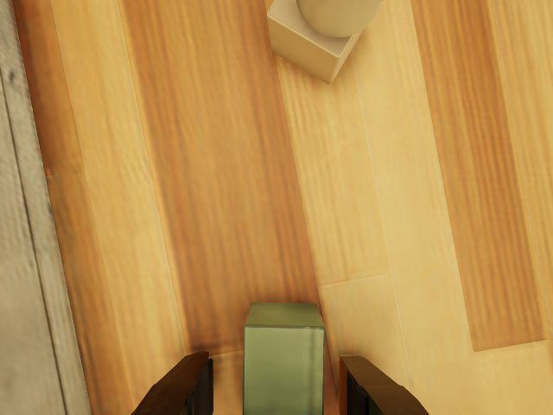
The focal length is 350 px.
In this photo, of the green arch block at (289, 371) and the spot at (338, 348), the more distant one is the spot at (338, 348).
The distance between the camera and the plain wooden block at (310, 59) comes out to 0.134 metres.
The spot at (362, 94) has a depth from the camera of 0.149 metres.
